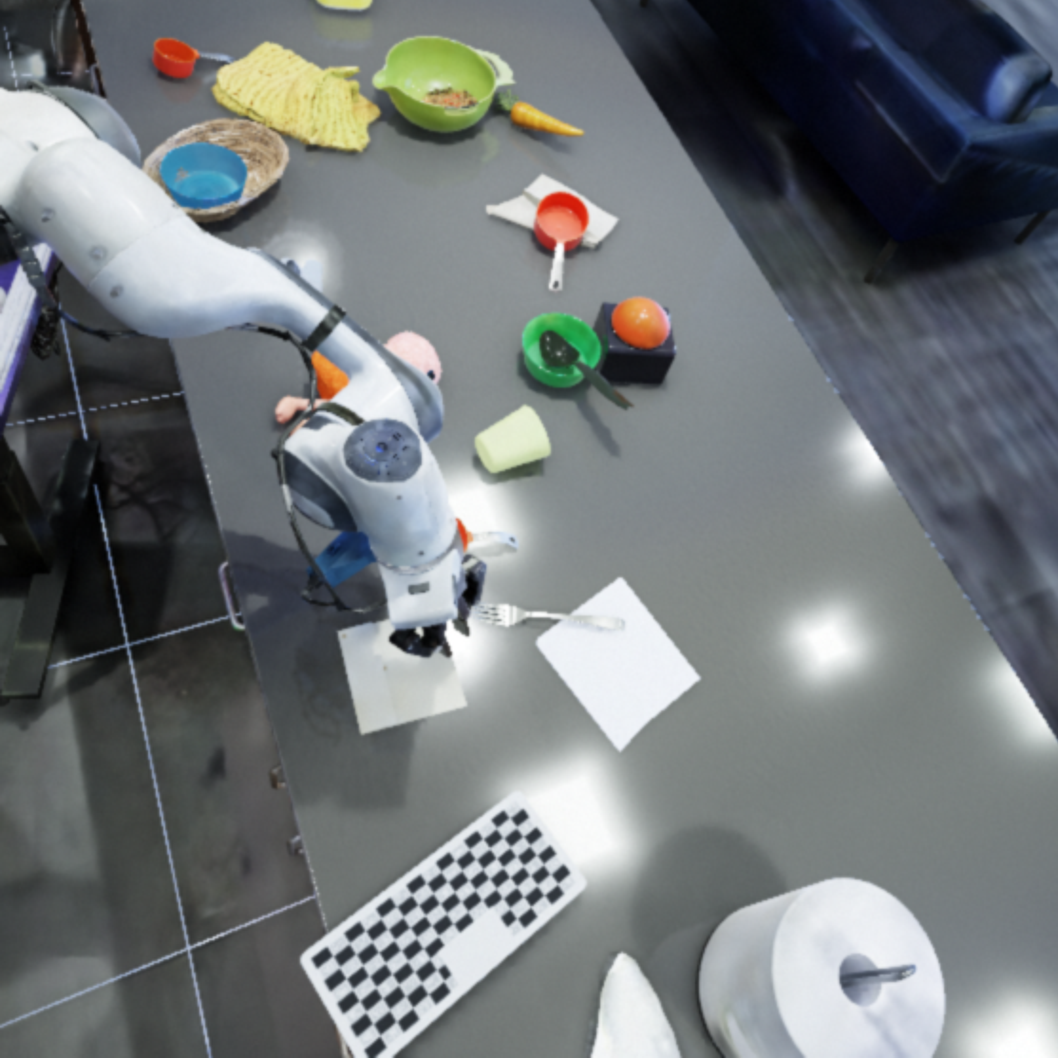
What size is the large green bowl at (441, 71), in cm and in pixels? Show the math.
Physical span ≈ 19.6 cm
Edge pixels: (402, 40), (482, 115)
Apparent span = √((482 − 402)² + (115 − 40)²) = 110 px
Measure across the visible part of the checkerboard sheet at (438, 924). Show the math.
Physical span ≈ 12.9 cm
Edge pixels: (402, 877), (480, 979)
Apparent span = √((480 − 402)² + (979 − 877)²) = 128 px
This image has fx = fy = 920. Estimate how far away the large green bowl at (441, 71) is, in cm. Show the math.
Distance = focal length × physical span / apparent span = 920 × 19.6 / 110 = 163.9 cm
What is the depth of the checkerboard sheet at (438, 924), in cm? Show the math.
Distance = focal length × physical span / apparent span = 920 × 12.9 / 128 = 92.7 cm
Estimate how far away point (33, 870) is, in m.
1.666
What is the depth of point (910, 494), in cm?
265.0
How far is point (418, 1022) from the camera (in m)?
0.899
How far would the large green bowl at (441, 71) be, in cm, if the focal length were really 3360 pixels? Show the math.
Distance = focal length × physical span / apparent span = 3360 × 19.6 / 110 = 598.7 cm
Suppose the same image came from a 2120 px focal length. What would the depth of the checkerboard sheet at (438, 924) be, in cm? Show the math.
Distance = focal length × physical span / apparent span = 2120 × 12.9 / 128 = 213.7 cm
